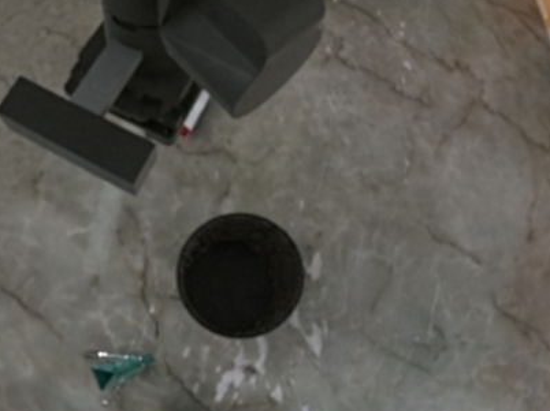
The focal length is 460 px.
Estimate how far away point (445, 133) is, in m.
0.49
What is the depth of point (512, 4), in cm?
60.6
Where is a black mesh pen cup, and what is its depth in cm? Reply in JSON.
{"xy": [219, 288], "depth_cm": 39.3}
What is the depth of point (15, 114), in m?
0.22
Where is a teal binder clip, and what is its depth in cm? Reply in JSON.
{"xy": [110, 376], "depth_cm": 32.9}
